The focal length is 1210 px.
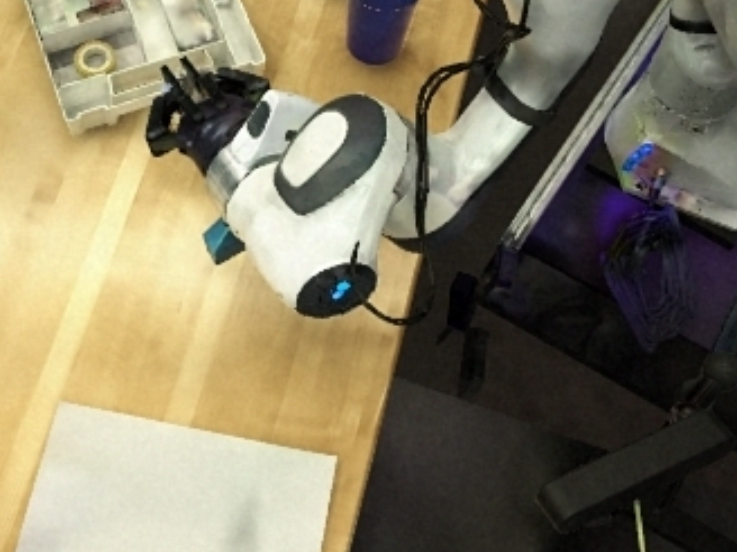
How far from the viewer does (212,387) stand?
3.943 ft

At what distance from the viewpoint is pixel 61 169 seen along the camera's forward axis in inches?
50.24

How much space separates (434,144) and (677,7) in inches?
18.18

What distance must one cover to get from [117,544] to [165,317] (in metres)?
0.23

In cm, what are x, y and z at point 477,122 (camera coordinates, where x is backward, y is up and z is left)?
(-103.8, 13.1, -9.2)

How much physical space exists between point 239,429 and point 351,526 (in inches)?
5.60

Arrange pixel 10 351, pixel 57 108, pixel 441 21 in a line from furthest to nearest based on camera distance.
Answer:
pixel 441 21 → pixel 57 108 → pixel 10 351

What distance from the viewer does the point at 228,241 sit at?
1.12 meters

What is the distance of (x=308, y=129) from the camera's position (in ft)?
3.21

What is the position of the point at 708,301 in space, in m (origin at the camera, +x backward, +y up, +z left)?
(-1.531, -0.030, -0.413)

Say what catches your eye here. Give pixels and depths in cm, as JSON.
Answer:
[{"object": "white compartment tray", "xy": [158, 16], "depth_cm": 135.6}]

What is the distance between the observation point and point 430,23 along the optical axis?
1.39 m

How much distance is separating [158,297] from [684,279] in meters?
0.66

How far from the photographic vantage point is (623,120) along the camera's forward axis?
1.52 metres

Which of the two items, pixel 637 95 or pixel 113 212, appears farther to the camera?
pixel 637 95

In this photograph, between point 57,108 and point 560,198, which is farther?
point 560,198

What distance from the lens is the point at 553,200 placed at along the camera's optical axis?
156.3cm

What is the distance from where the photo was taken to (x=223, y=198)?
1.04m
